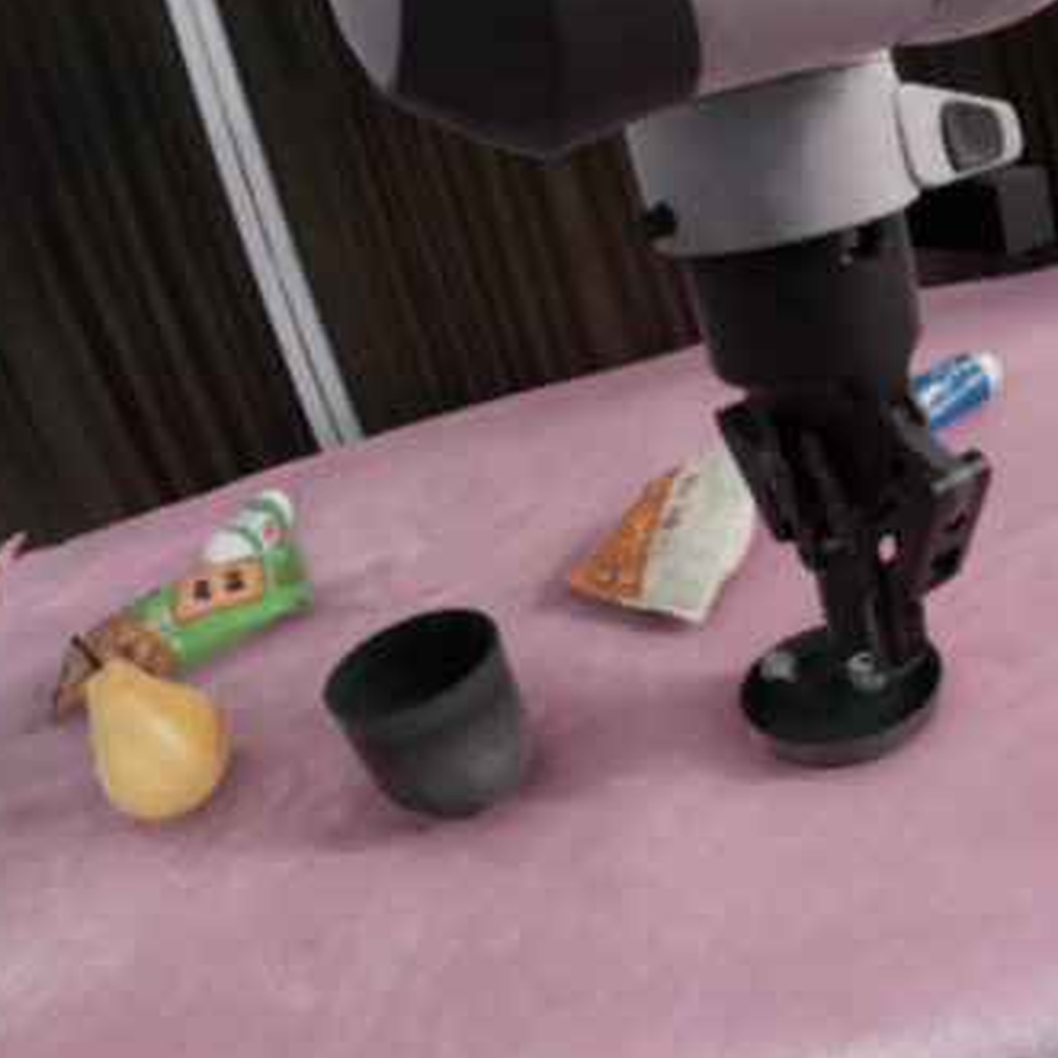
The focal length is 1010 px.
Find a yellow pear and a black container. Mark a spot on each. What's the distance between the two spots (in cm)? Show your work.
Yellow pear: pixel (177, 764), depth ≈ 43.8 cm
Black container: pixel (460, 761), depth ≈ 37.1 cm
Offset across the image ≈ 15.7 cm
Depth offset = 43.8 − 37.1 = 6.7 cm
Total distance = √(offset across the image² + depth offset²) = √(15.7² + 6.7²) = 17.1 cm
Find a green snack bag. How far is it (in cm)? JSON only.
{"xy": [193, 604], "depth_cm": 60.5}
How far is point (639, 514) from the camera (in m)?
0.547
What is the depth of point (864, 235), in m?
0.292
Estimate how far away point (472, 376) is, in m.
0.932
